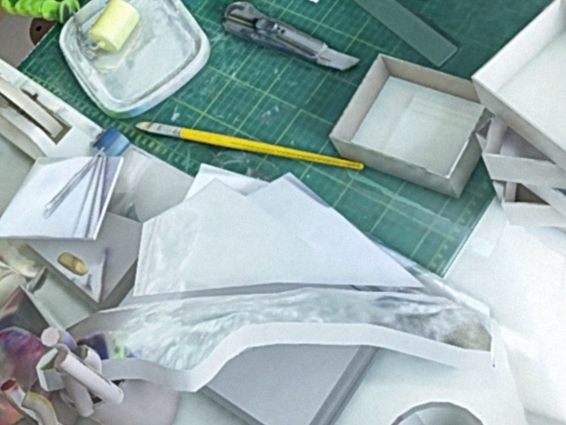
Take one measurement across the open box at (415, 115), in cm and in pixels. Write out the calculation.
Real size ≈ 11.1 cm
Opposite edges: (394, 175), (432, 69)
Size in pixels = √((432 - 394)² + (175 - 69)²) = 113 px
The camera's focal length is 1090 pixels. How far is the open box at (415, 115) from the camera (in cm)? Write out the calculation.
Depth = focal length · real size / size in pixels = 1090 · 11.1 / 113 = 107.1 cm
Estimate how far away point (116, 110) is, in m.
1.171
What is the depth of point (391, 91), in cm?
111.1
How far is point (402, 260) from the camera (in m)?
0.991
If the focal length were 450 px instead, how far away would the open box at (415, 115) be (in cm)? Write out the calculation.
Depth = focal length · real size / size in pixels = 450 · 11.1 / 113 = 44.2 cm
